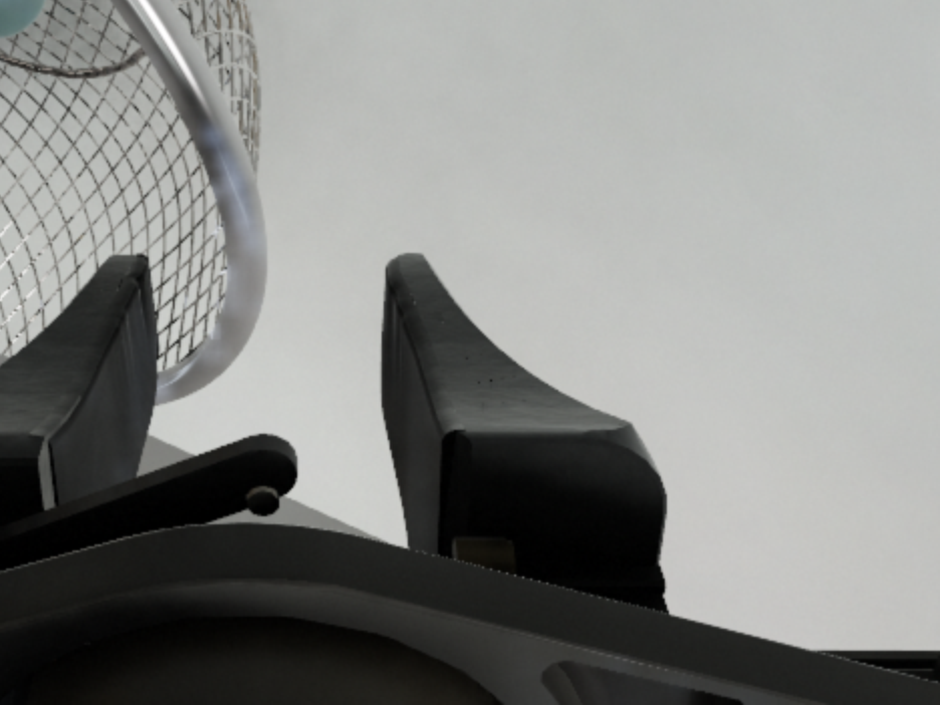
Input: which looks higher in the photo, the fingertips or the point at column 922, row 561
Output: In the photo, the fingertips appear higher than the point at column 922, row 561.
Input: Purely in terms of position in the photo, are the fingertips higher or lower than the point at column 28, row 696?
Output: In the photo, the fingertips appear higher than the point at column 28, row 696.
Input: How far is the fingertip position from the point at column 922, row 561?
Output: My estimate: 0.186m.
